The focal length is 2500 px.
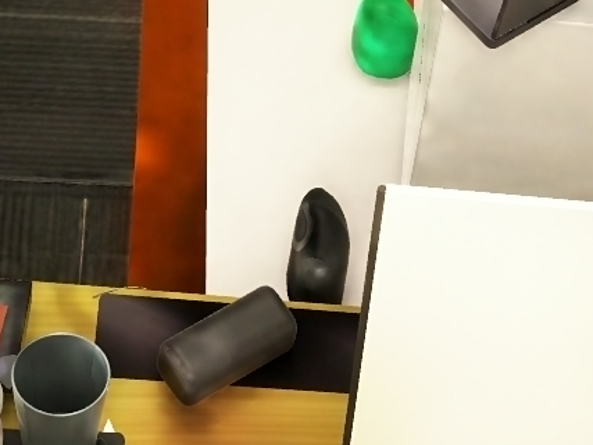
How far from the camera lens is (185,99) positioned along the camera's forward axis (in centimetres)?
352.5

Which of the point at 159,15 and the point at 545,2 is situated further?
the point at 159,15

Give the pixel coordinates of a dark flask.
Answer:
(209, 365)

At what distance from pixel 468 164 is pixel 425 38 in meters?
0.143

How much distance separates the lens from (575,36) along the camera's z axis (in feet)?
7.463

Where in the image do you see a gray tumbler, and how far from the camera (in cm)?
[74, 385], 229.6 cm

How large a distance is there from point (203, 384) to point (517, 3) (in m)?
0.457

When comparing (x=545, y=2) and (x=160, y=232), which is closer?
(x=545, y=2)

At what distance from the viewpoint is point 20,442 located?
7.589 ft

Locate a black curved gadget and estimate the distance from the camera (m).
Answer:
(313, 255), 2.517 m

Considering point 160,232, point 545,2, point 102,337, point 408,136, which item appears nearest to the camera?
point 545,2

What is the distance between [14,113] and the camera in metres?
3.494

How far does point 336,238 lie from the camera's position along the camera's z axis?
8.284 ft

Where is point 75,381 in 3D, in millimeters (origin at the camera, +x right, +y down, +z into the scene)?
(-203, 146, 2290)

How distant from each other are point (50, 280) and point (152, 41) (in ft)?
1.416

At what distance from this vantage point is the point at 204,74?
3.553 meters

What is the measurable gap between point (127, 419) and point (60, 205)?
110.6 cm

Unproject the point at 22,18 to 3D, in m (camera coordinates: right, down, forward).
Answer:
(-0.394, -0.293, 3.591)

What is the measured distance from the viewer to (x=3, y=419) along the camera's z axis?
2.328m

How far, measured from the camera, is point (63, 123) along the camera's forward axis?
3.490 metres
